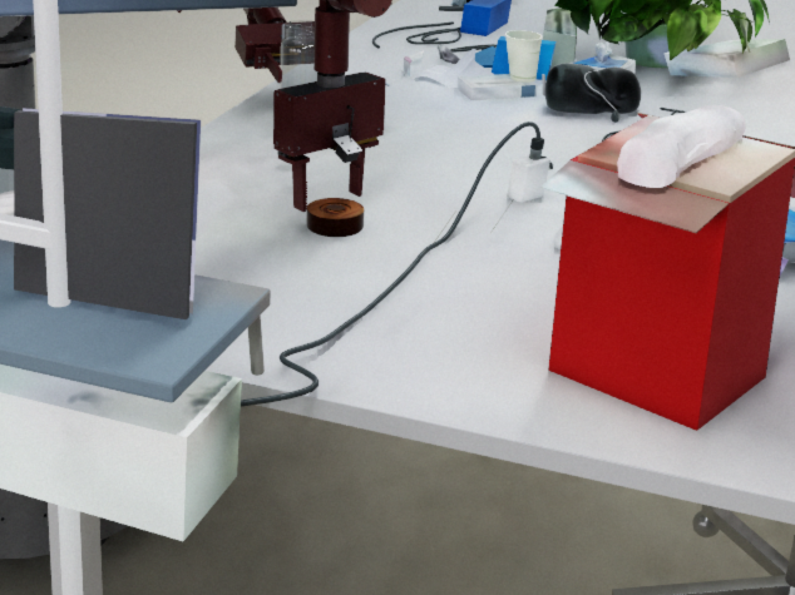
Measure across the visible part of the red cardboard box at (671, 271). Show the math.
Actual span ≈ 23.2 cm
Edge pixels: (560, 254), (777, 289)
Span in pixels = √((777 - 560)² + (289 - 254)²) = 220 px
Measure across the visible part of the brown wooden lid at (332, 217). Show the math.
Actual span ≈ 7.9 cm
Edge pixels: (305, 217), (363, 217)
Span in pixels = 363 - 305 = 58 px
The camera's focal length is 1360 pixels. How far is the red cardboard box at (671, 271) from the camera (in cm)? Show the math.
Depth = focal length · actual span / span in pixels = 1360 · 23.2 / 220 = 143.4 cm
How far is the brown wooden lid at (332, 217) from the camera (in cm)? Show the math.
Depth = focal length · actual span / span in pixels = 1360 · 7.9 / 58 = 185.2 cm
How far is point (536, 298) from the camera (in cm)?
167.8
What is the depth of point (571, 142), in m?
2.254
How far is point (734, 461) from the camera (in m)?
1.335
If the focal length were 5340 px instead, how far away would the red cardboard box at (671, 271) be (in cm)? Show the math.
Depth = focal length · actual span / span in pixels = 5340 · 23.2 / 220 = 563.1 cm
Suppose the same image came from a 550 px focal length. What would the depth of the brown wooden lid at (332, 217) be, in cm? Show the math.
Depth = focal length · actual span / span in pixels = 550 · 7.9 / 58 = 74.9 cm
